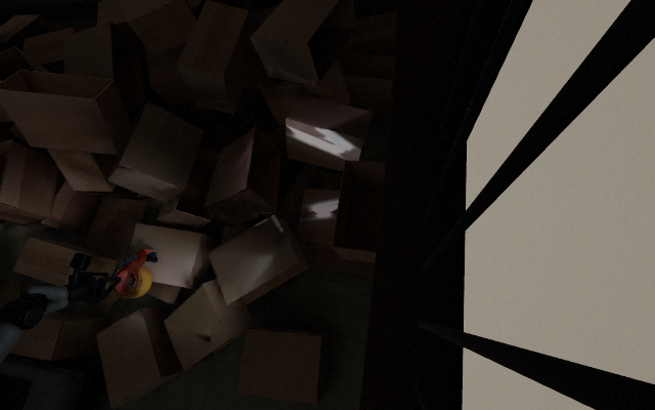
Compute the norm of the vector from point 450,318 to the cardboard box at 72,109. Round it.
112 cm
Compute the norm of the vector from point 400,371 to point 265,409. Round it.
70 cm
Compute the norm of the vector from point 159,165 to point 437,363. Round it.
91 cm
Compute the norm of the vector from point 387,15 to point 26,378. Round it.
188 cm
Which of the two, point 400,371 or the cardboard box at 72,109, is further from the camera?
The cardboard box at 72,109
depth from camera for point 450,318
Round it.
59 cm
